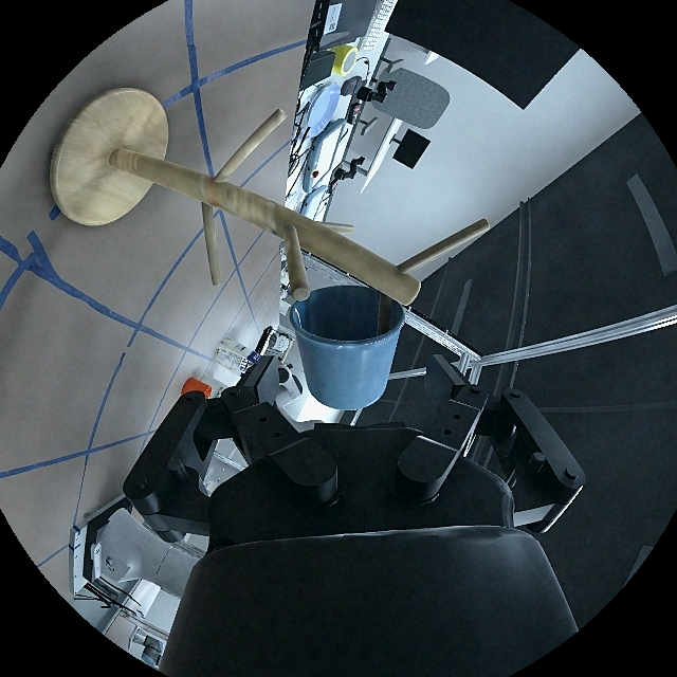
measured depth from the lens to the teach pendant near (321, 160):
83.5 cm
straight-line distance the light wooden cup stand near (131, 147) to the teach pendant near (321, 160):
86.9 cm
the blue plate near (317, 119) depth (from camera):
63.3 cm
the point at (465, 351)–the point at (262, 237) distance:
84.9 cm
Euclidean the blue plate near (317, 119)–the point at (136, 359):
84.4 cm
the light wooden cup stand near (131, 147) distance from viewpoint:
13.8 cm
